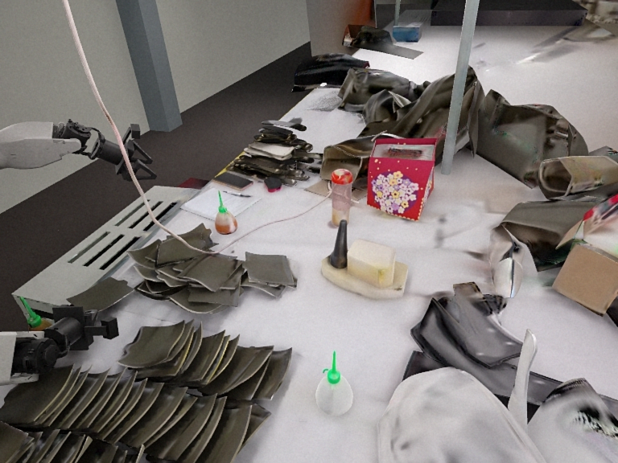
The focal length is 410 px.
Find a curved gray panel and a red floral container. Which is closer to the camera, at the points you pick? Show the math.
Curved gray panel: pixel (96, 300), depth ≈ 104.6 cm
Red floral container: pixel (412, 161), depth ≈ 126.9 cm
Comparison: 104.6 < 126.9
Closer to the camera: curved gray panel
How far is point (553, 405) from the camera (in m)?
0.674
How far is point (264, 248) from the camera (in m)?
1.253
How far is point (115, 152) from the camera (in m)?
1.120
